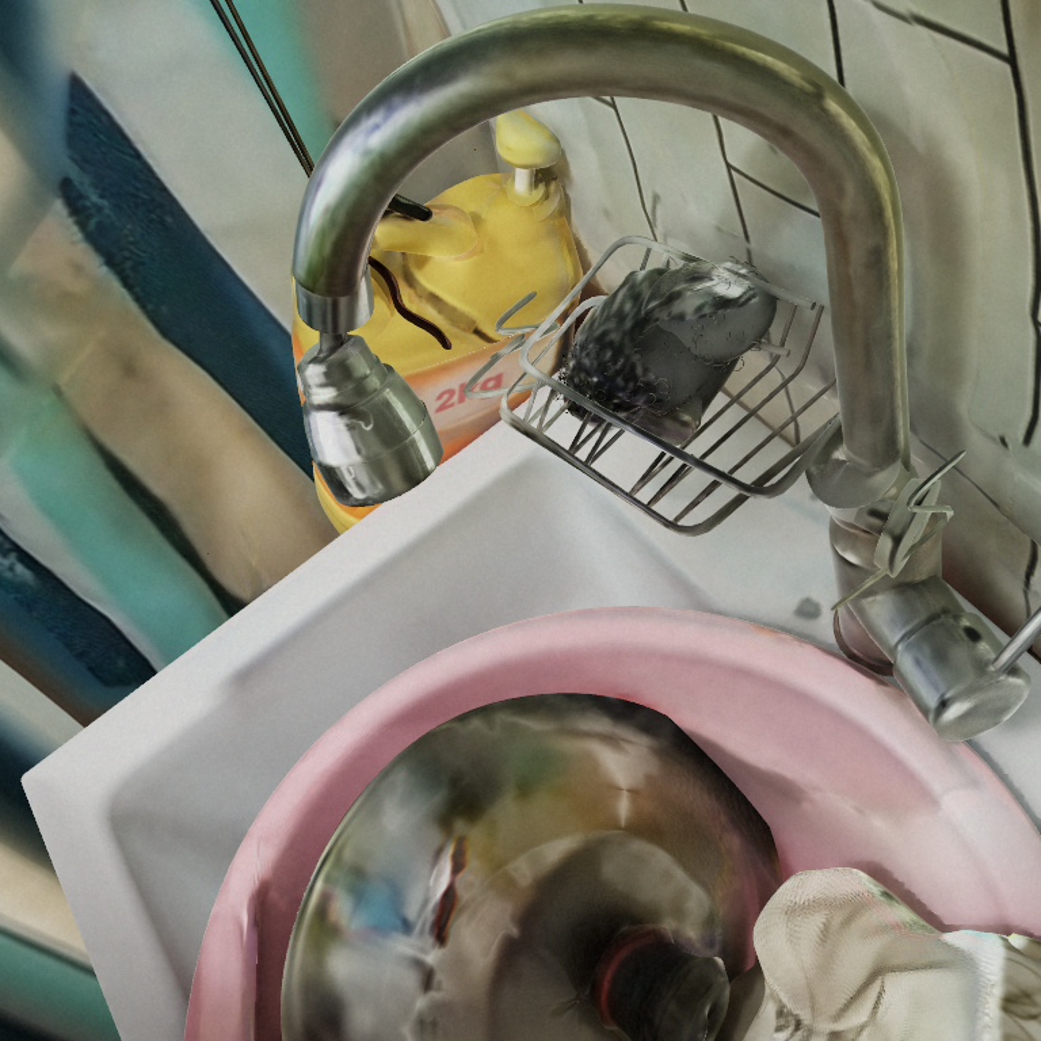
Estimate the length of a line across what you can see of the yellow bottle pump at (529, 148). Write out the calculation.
Real span ~ 2.9 cm
Edge pixels: (503, 159), (557, 137)
Span in pixels = sqrt((557 - 503)**2 + (159 - 137)**2) = 58 px
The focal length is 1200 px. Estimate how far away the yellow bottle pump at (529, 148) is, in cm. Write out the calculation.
Depth = focal length * real span / span in pixels = 1200 * 2.9 / 58 = 60.0 cm
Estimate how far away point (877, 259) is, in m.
0.354
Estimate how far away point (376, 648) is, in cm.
68.0
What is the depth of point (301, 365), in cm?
38.8
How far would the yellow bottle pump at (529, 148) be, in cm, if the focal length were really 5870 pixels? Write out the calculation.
Depth = focal length * real span / span in pixels = 5870 * 2.9 / 58 = 293.5 cm
